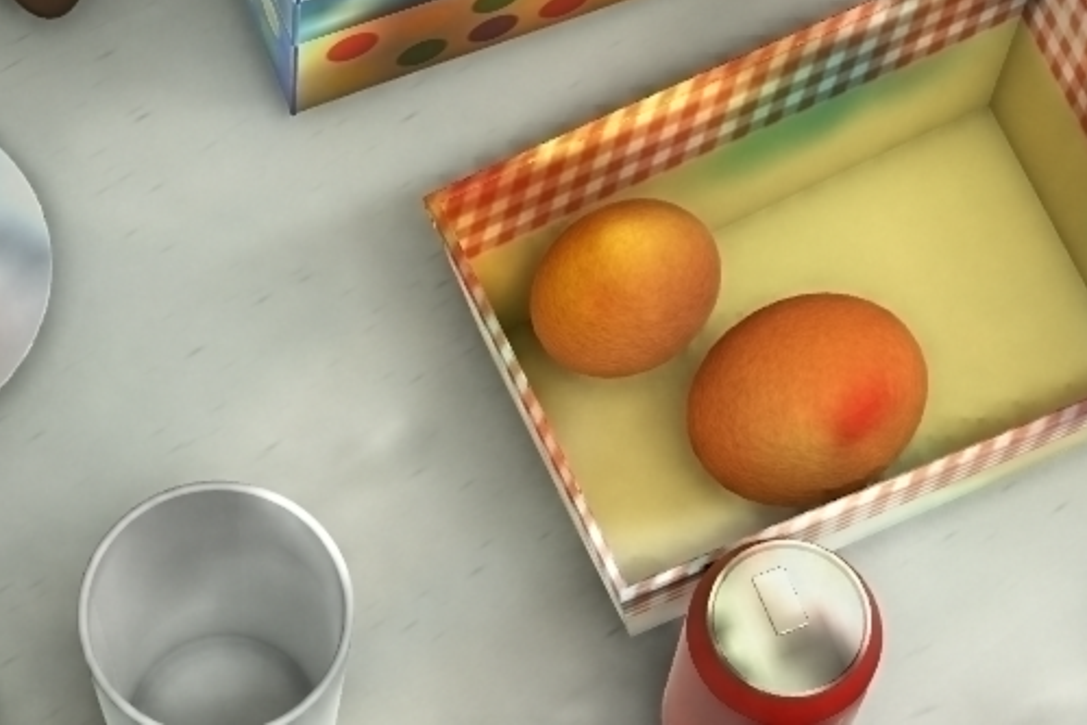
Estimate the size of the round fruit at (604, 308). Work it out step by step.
Actual size ~ 7.5 cm
Endpoints: (555, 359), (696, 217)
Size in the image = sqrt((696 - 555)**2 + (359 - 217)**2) = 200 px
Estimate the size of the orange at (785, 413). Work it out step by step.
Actual size ~ 8.8 cm
Endpoints: (703, 468), (910, 331)
Size in the image = sqrt((910 - 703)**2 + (468 - 331)**2) = 248 px
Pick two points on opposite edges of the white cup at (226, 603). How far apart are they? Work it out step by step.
Actual size ~ 8.8 cm
Endpoints: (76, 603), (354, 603)
Size in the image = 354 - 76 = 278 px
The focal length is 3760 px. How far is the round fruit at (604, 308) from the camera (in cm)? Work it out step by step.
Depth = focal length * actual size / size in the image = 3760 * 7.5 / 200 = 141.0 cm
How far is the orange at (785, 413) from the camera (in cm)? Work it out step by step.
Depth = focal length * actual size / size in the image = 3760 * 8.8 / 248 = 133.4 cm
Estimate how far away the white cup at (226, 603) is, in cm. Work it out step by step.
Depth = focal length * actual size / size in the image = 3760 * 8.8 / 278 = 119.0 cm
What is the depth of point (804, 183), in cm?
143.5
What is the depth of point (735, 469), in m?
1.329
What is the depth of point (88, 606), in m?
1.190
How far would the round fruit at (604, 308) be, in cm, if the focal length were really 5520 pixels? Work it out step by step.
Depth = focal length * actual size / size in the image = 5520 * 7.5 / 200 = 207.0 cm
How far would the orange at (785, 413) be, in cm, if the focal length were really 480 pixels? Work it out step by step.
Depth = focal length * actual size / size in the image = 480 * 8.8 / 248 = 17.0 cm
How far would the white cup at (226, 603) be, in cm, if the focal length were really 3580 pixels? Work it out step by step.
Depth = focal length * actual size / size in the image = 3580 * 8.8 / 278 = 113.3 cm
